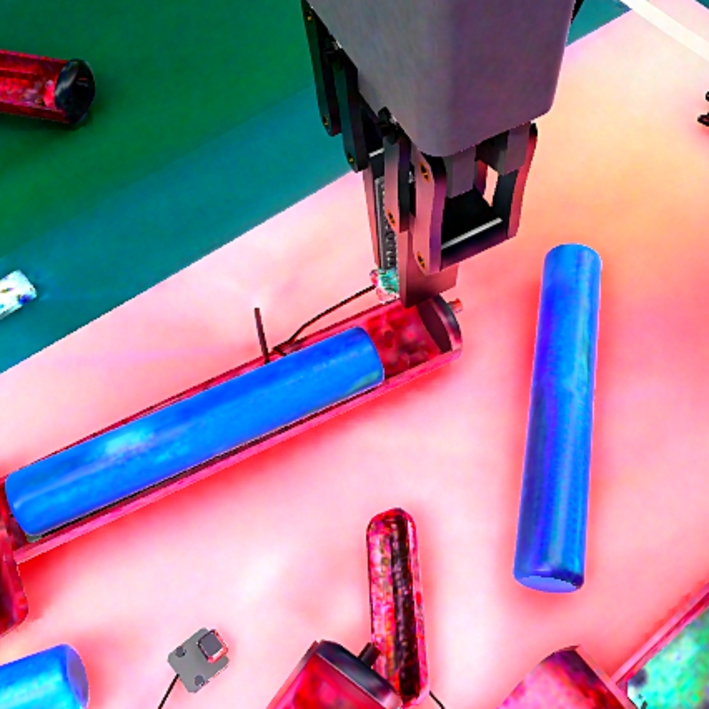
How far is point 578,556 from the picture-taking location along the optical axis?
284mm

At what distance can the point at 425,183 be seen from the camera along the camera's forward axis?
8.99 inches

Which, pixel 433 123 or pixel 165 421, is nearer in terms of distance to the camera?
pixel 433 123

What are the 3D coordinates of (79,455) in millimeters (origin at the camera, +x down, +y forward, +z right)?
(36, 300, -98)

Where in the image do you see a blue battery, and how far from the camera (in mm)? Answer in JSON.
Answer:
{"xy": [558, 531], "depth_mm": 285}

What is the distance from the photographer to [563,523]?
287 millimetres

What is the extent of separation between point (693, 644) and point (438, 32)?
0.217 metres

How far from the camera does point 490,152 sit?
232 mm

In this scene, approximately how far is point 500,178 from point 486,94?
5.8 centimetres

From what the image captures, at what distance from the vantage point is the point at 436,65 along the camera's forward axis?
183 millimetres

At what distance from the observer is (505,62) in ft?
0.623

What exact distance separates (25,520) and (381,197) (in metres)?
0.170

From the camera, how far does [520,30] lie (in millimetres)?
184

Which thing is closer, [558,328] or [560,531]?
[560,531]

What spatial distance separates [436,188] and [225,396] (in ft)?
0.406

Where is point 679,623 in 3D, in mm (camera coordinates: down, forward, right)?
(91, 279, 110)

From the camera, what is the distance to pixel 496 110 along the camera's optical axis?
0.203 meters

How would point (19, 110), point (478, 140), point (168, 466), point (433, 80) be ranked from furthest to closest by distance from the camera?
point (19, 110), point (168, 466), point (478, 140), point (433, 80)
